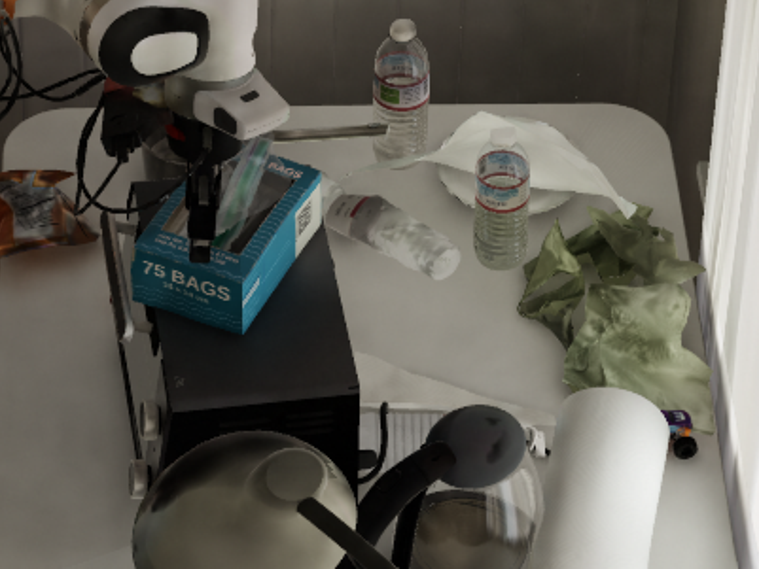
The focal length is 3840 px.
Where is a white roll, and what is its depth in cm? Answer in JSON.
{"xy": [589, 479], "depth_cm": 398.7}
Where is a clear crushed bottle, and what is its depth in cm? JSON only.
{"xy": [434, 248], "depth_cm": 436.1}
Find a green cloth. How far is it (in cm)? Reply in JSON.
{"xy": [652, 369], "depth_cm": 425.8}
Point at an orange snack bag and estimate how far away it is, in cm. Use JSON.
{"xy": [17, 227], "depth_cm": 436.3}
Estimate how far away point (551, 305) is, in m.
4.299
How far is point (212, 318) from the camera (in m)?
4.007
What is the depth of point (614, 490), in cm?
398.3
